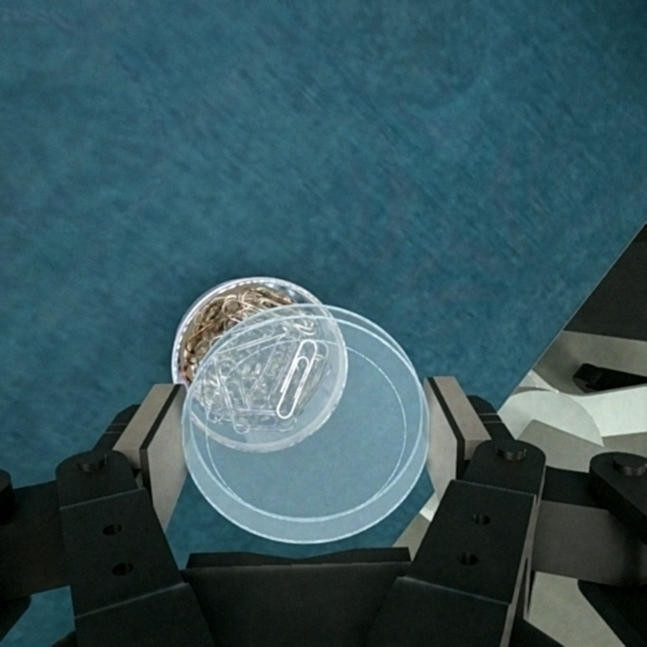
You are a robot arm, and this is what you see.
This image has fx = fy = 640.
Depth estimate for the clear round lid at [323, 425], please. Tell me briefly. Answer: Looks like 15.1 centimeters.
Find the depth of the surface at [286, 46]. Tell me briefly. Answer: Depth: 24.0 centimeters.
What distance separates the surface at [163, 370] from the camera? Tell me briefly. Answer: Maybe 23.9 centimeters.
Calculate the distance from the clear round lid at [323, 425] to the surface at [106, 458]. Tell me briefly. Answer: 5.3 centimeters
